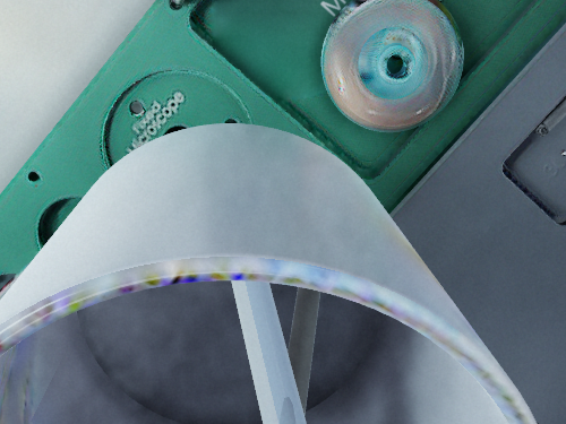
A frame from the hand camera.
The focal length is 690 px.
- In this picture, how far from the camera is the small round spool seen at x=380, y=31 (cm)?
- Roughly 20.4cm.
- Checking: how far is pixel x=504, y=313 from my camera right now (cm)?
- It's about 23.2cm away.
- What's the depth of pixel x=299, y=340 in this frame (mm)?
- It's 130mm away.
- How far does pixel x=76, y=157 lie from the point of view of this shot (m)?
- Depth: 0.212m.
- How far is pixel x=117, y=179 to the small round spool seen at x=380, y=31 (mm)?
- I'd say 109mm.
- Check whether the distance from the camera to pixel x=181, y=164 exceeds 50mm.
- yes
